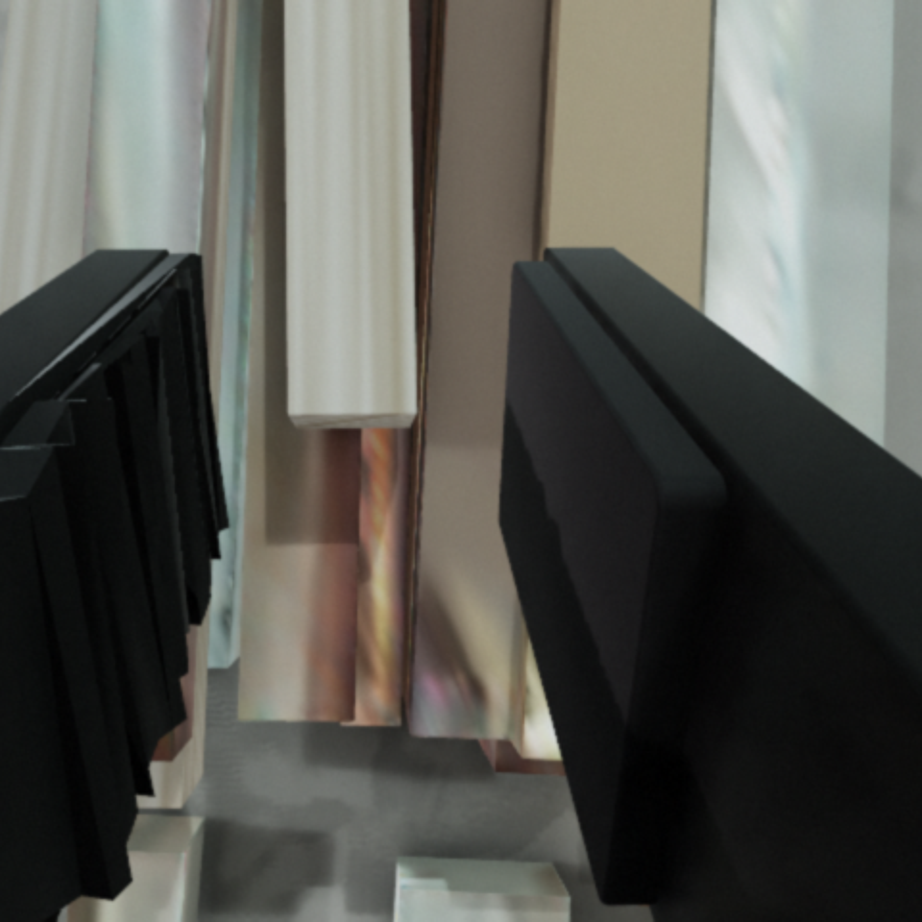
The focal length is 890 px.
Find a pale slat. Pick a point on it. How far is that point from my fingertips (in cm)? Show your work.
Where the fingertips would meet: pixel (360, 401), depth ≈ 8.5 cm
Pale slat: pixel (365, 329), depth ≈ 15.2 cm
Ahead = object depth - fingertip depth = 15.2 - 8.5 = 6.7 cm
Right of the fingertips ≈ -0.2 cm
Down from the fingertips ≈ -1.7 cm
Distance = sqrt(ahead^2 + right^2 + down^2) = sqrt(6.7^2 + (-0.2)^2 + (-1.7)^2) = 6.9 cm
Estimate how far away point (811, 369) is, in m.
0.170
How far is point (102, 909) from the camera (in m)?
0.189
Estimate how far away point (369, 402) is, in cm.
15.1
